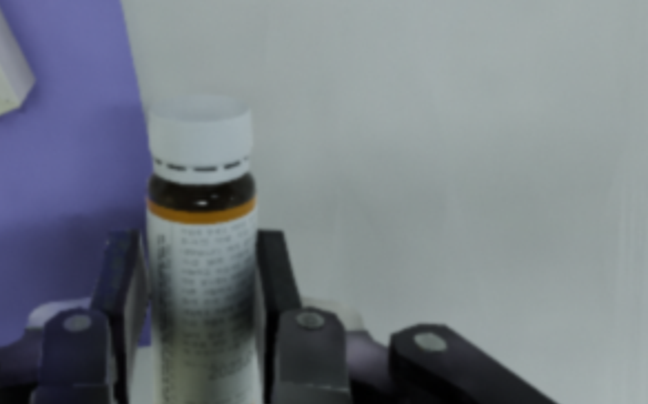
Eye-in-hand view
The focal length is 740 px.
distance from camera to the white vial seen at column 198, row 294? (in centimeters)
approx. 15.7 centimeters
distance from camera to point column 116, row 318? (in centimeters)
approx. 13.5 centimeters
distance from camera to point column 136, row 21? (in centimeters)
approx. 23.8 centimeters
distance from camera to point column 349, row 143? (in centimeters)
approx. 26.0 centimeters
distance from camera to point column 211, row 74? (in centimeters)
approx. 24.7 centimeters
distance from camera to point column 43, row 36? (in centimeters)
approx. 23.7 centimeters
